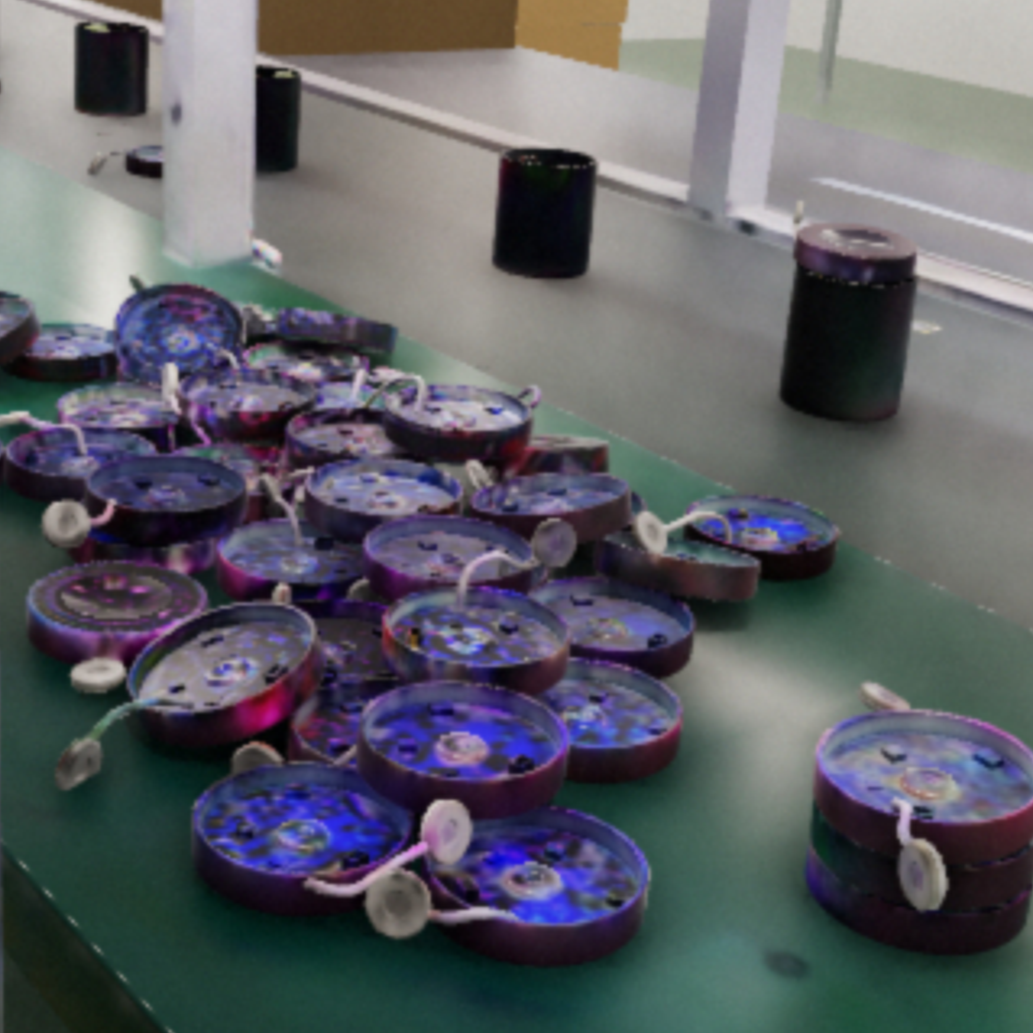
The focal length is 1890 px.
* **lens-to-white post at (x=218, y=137) distance (centimeters):** 109.7
* **the black cylinder at (x=558, y=247) width across (centimeters):** 6.0
